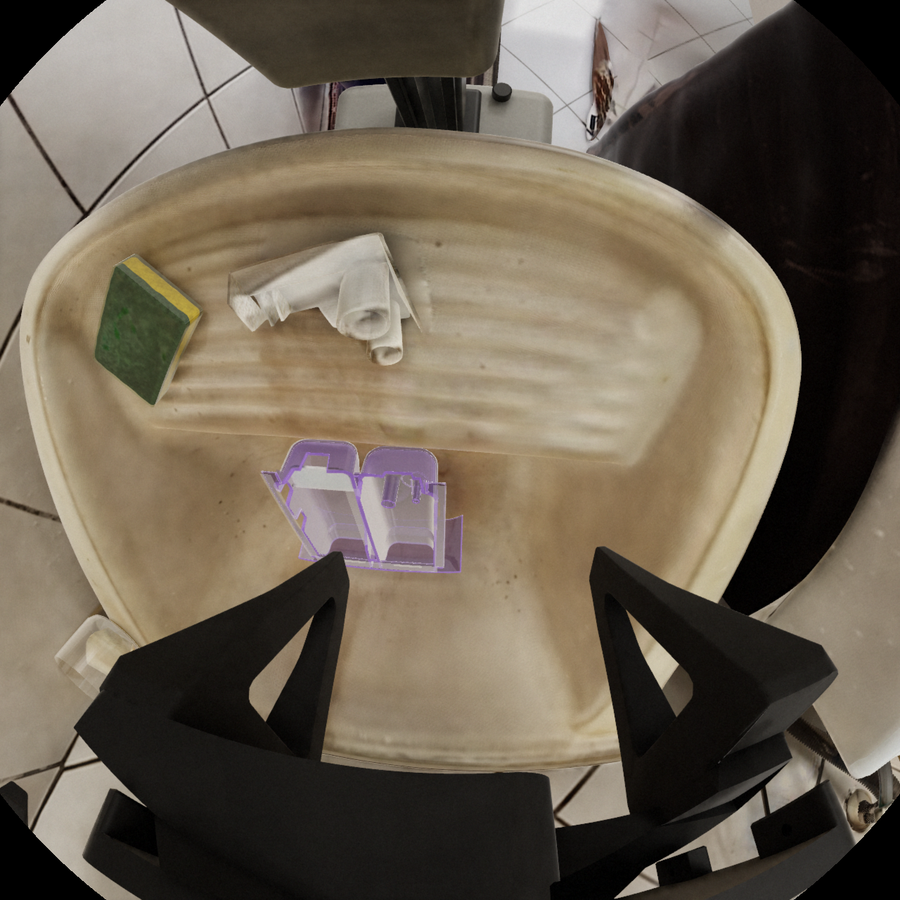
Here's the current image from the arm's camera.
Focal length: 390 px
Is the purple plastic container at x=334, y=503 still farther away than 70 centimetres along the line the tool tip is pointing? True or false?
False.
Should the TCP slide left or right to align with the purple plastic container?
Left.
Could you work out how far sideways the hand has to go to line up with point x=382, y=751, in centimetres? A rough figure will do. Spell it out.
Left: eight centimetres.
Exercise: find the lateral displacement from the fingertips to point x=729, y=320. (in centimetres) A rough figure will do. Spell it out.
Right: seventeen centimetres.
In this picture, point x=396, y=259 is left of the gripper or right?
Left.
